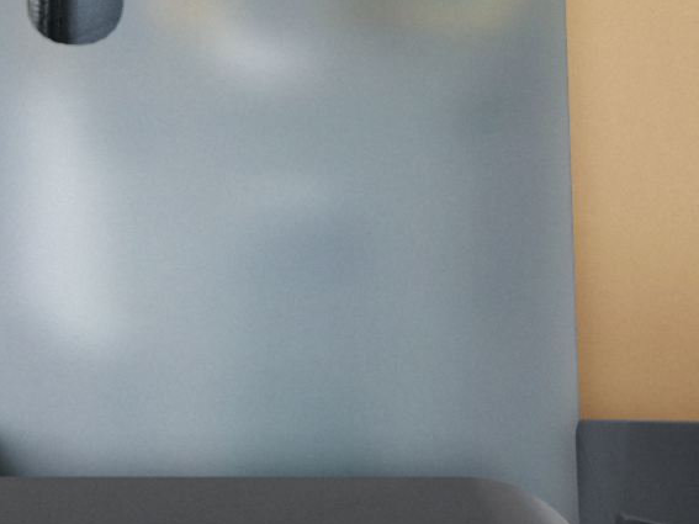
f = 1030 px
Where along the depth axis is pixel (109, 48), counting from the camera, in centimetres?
Relative to the camera, pixel (109, 48) sits at a depth of 12 cm.
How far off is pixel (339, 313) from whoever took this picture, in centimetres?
The range from the camera to pixel (339, 313) is 12 cm.
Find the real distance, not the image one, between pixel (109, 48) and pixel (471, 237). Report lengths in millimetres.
The 3D distance between pixel (109, 48) and pixel (471, 237) comes to 50 mm.
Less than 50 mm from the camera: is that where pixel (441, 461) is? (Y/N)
N.
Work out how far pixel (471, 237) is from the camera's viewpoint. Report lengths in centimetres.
Pixel (471, 237) sits 13 cm from the camera.
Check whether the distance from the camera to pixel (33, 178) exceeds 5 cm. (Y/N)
Y.
